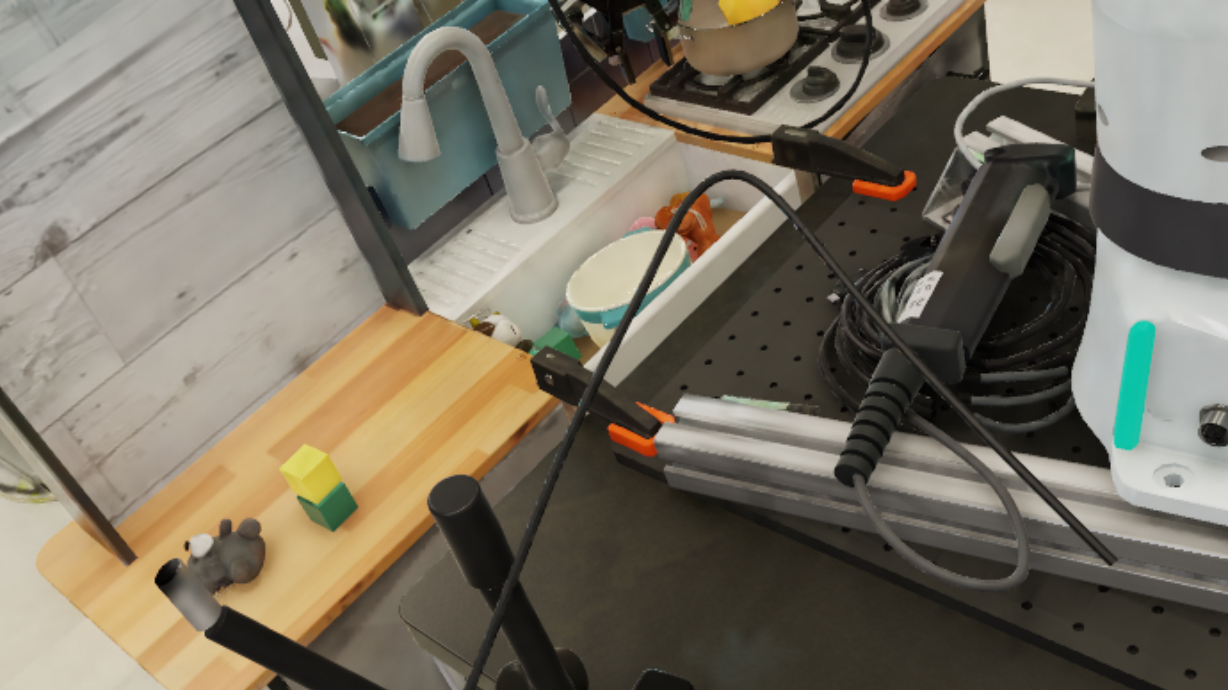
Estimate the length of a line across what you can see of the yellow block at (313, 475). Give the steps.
Actual size: about 4.1 cm
Edge pixels: (292, 455), (330, 492)
Size in the image = sqrt((330 - 292)^2 + (492 - 455)^2) = 53 px
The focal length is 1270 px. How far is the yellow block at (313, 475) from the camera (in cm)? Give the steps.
Distance from the camera = focal length * actual size / size in the image = 1270 * 4.1 / 53 = 98.2 cm
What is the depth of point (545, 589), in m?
0.712
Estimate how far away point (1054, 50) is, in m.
2.260
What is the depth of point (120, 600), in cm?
101.4
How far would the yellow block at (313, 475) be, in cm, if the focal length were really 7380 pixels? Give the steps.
Distance from the camera = focal length * actual size / size in the image = 7380 * 4.1 / 53 = 570.9 cm
